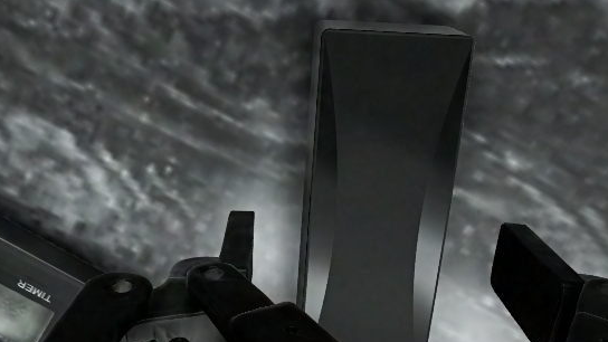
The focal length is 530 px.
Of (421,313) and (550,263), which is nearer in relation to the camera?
(550,263)

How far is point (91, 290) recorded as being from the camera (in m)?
0.107

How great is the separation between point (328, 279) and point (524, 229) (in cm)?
6.1

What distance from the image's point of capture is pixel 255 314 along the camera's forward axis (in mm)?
94

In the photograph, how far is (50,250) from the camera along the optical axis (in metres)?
0.189

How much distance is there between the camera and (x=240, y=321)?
94 millimetres

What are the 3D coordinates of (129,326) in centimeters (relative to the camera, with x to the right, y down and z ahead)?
(-3.4, 3.0, 10.1)

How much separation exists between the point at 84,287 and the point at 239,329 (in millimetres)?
36

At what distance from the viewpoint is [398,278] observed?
17.3cm

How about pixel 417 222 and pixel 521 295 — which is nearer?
pixel 521 295

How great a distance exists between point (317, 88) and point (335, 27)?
1.8 centimetres

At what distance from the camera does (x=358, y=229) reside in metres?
0.168

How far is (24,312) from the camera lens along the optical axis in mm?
192

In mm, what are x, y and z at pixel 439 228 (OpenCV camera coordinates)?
(42, 18, 167)

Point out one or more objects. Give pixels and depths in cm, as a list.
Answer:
- black oblong block (397,245): 17.0 cm

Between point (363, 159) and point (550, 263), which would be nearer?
point (550, 263)

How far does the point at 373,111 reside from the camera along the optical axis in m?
0.156

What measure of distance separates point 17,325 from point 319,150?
0.132 metres
